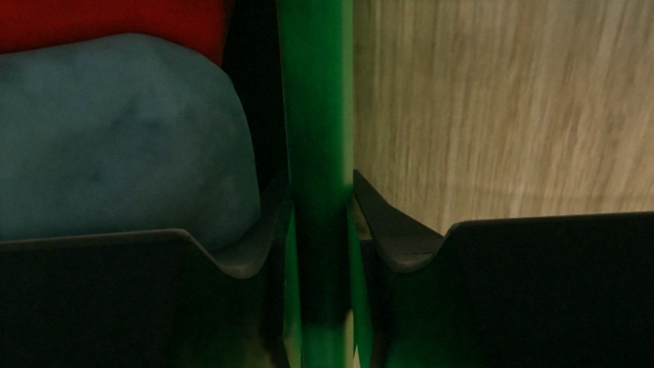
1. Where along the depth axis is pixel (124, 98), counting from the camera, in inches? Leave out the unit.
2.8
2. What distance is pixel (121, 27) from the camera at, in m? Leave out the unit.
0.078
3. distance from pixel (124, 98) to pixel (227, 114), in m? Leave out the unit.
0.018
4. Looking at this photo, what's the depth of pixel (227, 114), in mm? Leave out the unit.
86
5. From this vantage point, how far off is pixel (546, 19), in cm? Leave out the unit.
14.2
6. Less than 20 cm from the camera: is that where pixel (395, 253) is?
yes
